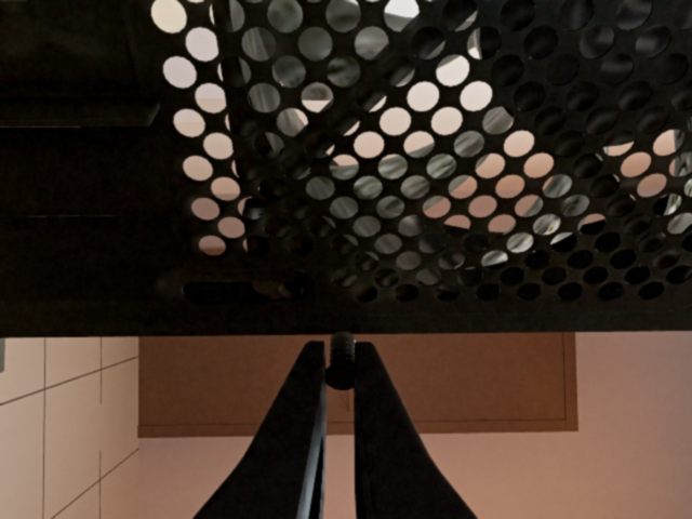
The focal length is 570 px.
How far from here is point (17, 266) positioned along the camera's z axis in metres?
0.108

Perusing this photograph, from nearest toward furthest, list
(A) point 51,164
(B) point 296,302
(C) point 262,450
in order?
(C) point 262,450 < (A) point 51,164 < (B) point 296,302

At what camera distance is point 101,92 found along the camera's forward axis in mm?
86

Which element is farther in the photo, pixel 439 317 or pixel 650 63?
pixel 439 317

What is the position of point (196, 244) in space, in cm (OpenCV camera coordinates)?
(-2.7, -0.3, 10.3)

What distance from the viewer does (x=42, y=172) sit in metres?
0.093

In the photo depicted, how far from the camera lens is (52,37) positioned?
0.081 m

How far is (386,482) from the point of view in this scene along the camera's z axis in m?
0.062

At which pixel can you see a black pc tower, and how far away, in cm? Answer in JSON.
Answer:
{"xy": [122, 215], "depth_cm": 9.9}

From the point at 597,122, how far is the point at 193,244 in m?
0.072

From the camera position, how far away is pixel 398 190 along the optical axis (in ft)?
0.316

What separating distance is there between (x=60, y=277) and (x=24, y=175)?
23 mm

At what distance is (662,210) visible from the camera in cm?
12.8

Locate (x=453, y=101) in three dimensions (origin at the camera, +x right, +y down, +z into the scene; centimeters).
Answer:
(1.6, -2.4, 8.6)

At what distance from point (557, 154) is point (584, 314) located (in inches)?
1.54

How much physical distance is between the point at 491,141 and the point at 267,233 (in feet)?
0.139

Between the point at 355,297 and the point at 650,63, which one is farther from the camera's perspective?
the point at 355,297

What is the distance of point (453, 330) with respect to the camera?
12.0 centimetres
